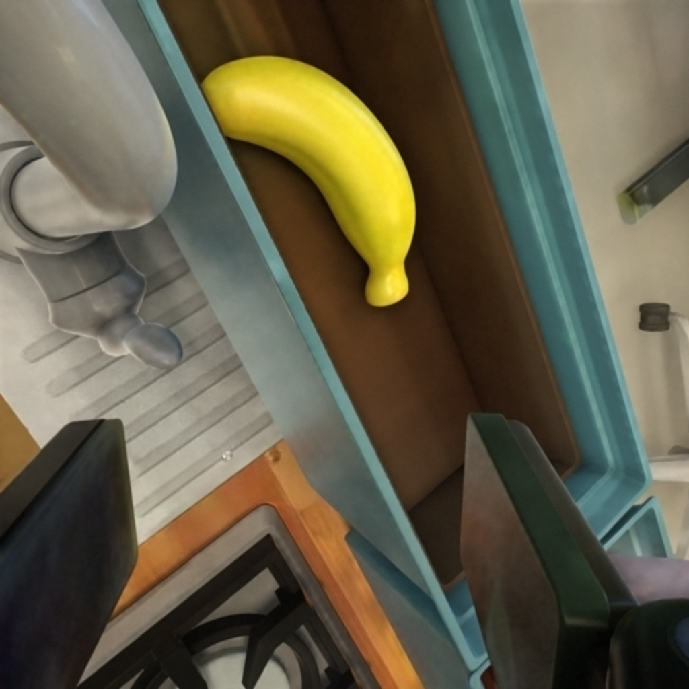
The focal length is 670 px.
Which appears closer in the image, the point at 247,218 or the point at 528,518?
the point at 528,518

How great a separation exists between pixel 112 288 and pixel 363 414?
103 mm

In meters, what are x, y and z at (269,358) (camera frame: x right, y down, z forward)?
(-0.027, 0.005, 0.240)

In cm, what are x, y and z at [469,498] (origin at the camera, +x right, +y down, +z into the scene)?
(1.6, 1.9, 8.3)

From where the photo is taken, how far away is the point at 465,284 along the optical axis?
0.818 feet

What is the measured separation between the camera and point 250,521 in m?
0.349

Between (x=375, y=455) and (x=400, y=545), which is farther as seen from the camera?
(x=400, y=545)

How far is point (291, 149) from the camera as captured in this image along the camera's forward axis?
0.201 meters

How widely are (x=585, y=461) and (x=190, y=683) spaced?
0.206 metres

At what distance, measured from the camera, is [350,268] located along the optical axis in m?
0.241

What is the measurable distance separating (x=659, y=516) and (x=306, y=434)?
14.0 centimetres

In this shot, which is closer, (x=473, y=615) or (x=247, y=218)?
(x=247, y=218)

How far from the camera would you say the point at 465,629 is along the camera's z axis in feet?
0.738

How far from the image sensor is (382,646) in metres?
0.417

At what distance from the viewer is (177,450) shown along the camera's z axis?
0.329 metres

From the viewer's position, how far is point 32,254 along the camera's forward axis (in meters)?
0.233

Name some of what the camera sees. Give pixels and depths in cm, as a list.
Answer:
- yellow banana (311, 138): 19.5 cm
